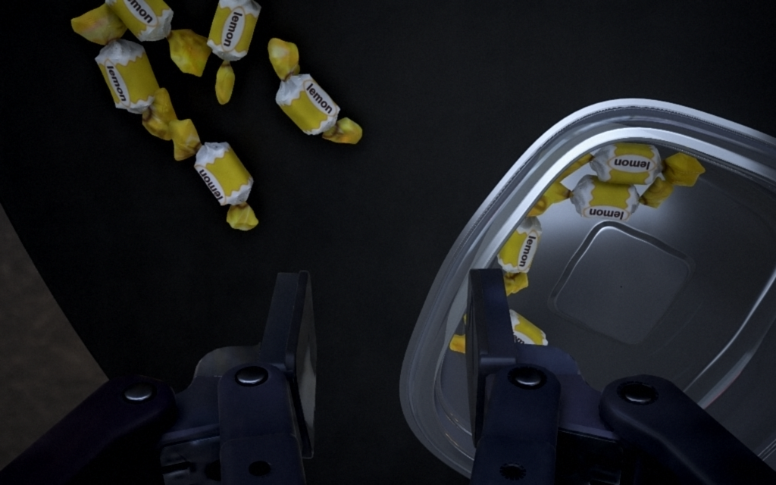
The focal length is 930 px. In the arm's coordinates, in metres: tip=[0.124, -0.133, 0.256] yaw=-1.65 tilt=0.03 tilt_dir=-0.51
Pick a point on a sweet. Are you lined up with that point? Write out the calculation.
Sweet: pixel (216, 171)
Where the gripper would land: (383, 91)
Gap right in the picture ~ -0.066 m
Gap up in the picture ~ -0.028 m
Picture right, in the arm's axes = (cos(yaw), sin(yaw)) = (cos(-1.65), sin(-1.65)) = (-0.079, -0.997)
Picture up, in the arm's axes = (-sin(yaw), cos(yaw)) = (0.997, -0.079)
Move = gap right * picture right + gap up * picture up = -0.066 * (-0.079, -0.997) + (-0.028) * (0.997, -0.079) = (-0.023, 0.068) m
New position = tip + move = (0.124, -0.133) + (-0.023, 0.068) = (0.101, -0.065) m
Distance to move = sqrt((-0.023)**2 + 0.068**2) = 0.072 m
Lined up (within 0.02 m)? 0.072 >= 0.02, so no
